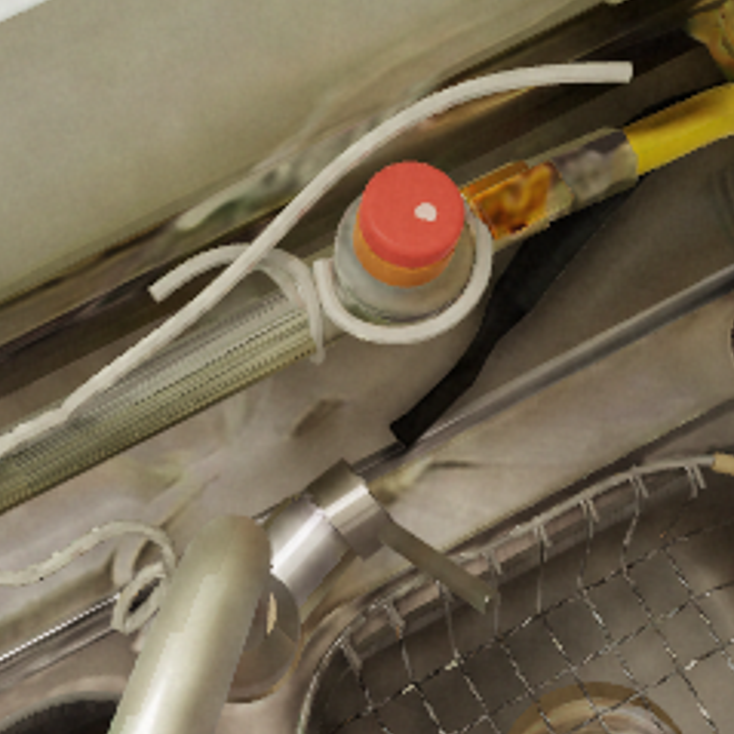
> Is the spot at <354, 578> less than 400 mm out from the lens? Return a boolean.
False
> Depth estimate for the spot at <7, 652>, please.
531 mm
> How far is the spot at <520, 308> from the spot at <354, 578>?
133 mm
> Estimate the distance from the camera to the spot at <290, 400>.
570 mm
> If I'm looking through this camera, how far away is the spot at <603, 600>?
734 mm
